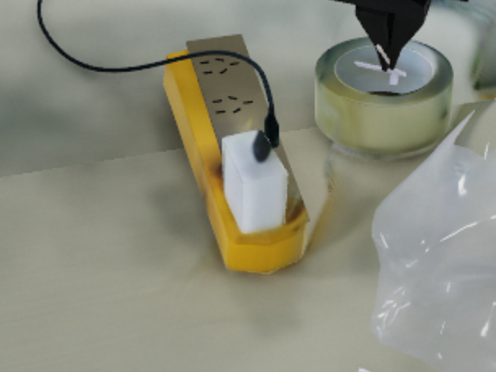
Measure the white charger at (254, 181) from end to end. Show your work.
Actual span ≈ 6.7 cm
Endpoints: (251, 130), (258, 231)
Span in pixels = √((258 − 251)² + (231 − 130)²) = 101 px
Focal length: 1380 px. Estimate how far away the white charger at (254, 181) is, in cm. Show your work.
Depth = focal length × actual span / span in pixels = 1380 × 6.7 / 101 = 91.5 cm
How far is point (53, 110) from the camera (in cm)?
107.5
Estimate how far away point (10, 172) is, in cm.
102.1
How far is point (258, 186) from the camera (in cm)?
89.5
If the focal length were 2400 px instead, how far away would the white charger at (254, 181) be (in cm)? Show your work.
Depth = focal length × actual span / span in pixels = 2400 × 6.7 / 101 = 159.2 cm
